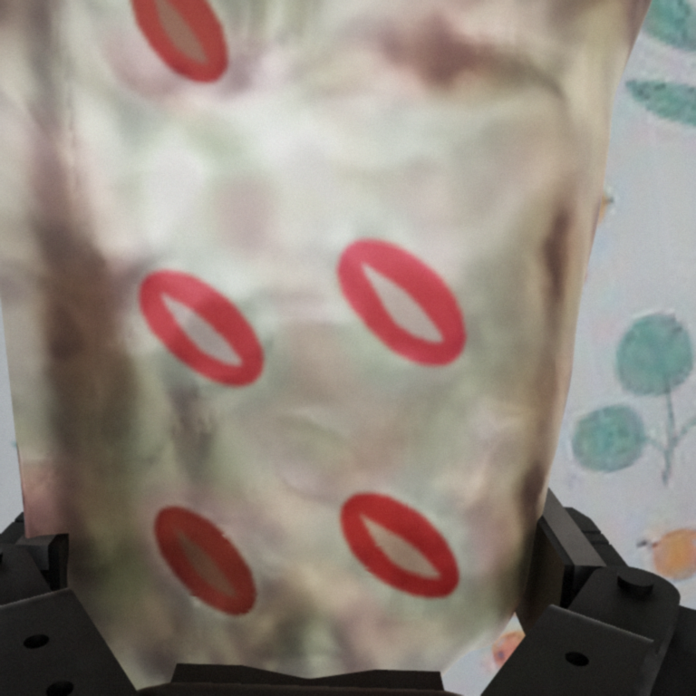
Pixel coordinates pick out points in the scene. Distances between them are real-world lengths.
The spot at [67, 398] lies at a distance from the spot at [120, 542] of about 0.025m.
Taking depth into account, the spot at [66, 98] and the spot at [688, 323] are 0.270m apart.
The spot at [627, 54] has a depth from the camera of 0.118m.
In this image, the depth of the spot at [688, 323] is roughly 0.300m.
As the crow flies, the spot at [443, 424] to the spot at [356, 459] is 0.015m.
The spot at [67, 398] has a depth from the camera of 0.109m.
